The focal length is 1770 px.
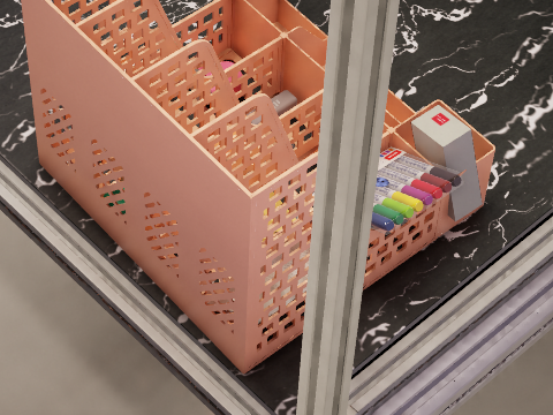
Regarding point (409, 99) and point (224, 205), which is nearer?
point (224, 205)

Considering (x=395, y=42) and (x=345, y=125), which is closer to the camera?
(x=345, y=125)

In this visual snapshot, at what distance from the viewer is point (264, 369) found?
1.674 metres

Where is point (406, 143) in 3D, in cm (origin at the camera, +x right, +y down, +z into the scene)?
(12.6, -6.2, 173.0)

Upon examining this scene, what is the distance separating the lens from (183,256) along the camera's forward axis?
5.360 feet

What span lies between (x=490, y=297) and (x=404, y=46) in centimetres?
32.8

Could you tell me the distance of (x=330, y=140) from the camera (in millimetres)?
1152

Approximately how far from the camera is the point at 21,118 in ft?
6.069

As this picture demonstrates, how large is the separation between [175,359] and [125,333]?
2.997 ft

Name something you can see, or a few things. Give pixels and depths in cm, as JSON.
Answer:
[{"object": "orange compartment organizer", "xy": [135, 135], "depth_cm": 157.5}]

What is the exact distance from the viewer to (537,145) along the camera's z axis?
1.852 m

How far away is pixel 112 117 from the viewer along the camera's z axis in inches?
62.80

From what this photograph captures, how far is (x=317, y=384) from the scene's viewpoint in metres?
1.378

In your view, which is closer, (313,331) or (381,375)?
(313,331)

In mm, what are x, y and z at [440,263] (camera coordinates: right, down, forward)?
(162, 55, 1756)

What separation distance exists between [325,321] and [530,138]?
0.618 metres

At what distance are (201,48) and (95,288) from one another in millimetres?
305

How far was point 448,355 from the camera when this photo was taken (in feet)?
5.683
